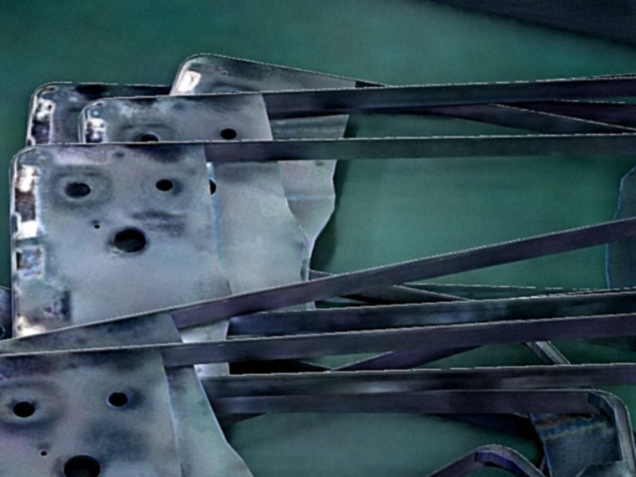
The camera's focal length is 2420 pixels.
> Let me know the depth of the spot at (602, 195). Reply in plain English.
The distance from the camera to the spot at (602, 195) is 63.4cm.
> How far is the spot at (380, 127) from me, looking through this camera? Reply in plain English.
The depth at the spot at (380, 127) is 65.0cm.
> If I'm looking through this camera, how far away is the spot at (417, 66)? Reply in plain English.
The z-distance from the camera to the spot at (417, 66) is 67.2cm.
> Distance of the spot at (349, 115) from the lens? Reply in plain English.
The spot at (349, 115) has a depth from the camera of 65.3cm.
> Compute the depth of the spot at (146, 85) in camera coordinates. Reply in plain English.
The spot at (146, 85) appears at a camera distance of 64.5cm.
> So is the spot at (474, 25) further from the camera than 90cm, would you say? Return a boolean.
false
> Could you estimate how far the spot at (98, 36) is from the camera? Reply in plain English.
The spot at (98, 36) lies at roughly 67.2cm from the camera.
